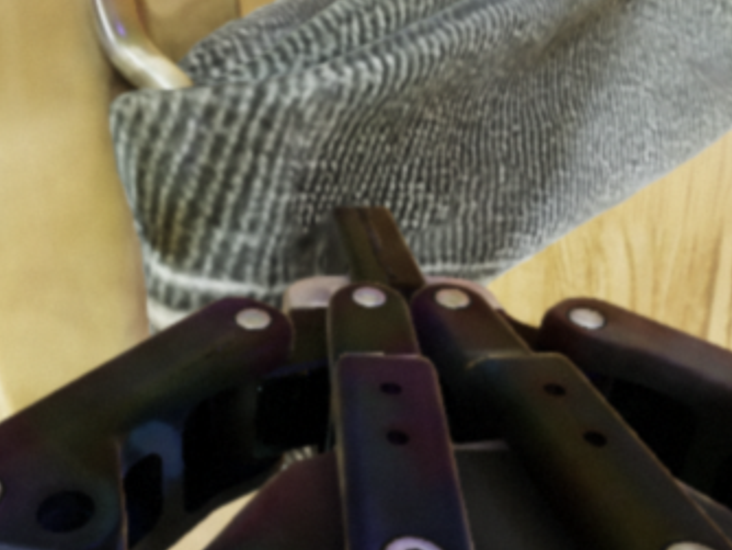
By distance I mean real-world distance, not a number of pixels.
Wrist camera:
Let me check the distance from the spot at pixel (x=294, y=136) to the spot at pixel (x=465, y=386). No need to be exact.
Approx. 8 centimeters.
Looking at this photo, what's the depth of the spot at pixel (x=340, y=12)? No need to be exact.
Approx. 21 centimeters.
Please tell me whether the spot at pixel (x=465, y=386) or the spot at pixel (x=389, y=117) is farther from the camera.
The spot at pixel (x=389, y=117).
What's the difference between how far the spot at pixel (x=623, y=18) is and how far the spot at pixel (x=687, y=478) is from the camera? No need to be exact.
Approx. 24 centimeters.
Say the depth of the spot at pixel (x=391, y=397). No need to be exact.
Approx. 10 centimeters.
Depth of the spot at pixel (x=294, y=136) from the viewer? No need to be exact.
Approx. 17 centimeters.
